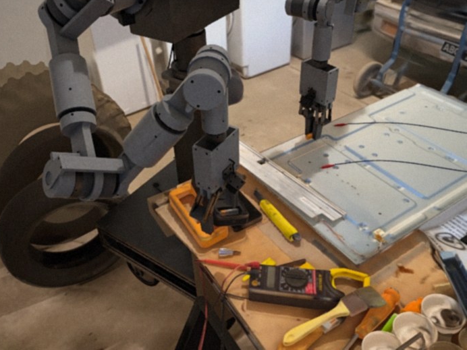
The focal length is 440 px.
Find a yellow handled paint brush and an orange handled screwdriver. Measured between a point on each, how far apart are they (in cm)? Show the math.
Yellow handled paint brush: pixel (370, 297), depth ≈ 84.2 cm
Orange handled screwdriver: pixel (388, 295), depth ≈ 85.6 cm
Offset in the image plane ≈ 3.9 cm
Depth offset = 85.6 - 84.2 = 1.4 cm
Straight-line distance = √(offset in the image plane² + depth offset²) = √(3.9² + 1.4²) = 4.1 cm
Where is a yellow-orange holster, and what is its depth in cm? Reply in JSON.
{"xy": [189, 221], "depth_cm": 105.3}
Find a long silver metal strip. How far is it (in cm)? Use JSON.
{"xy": [316, 204], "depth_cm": 105.1}
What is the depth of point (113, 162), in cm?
78.6
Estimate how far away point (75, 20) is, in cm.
85.5
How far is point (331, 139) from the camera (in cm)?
128.1
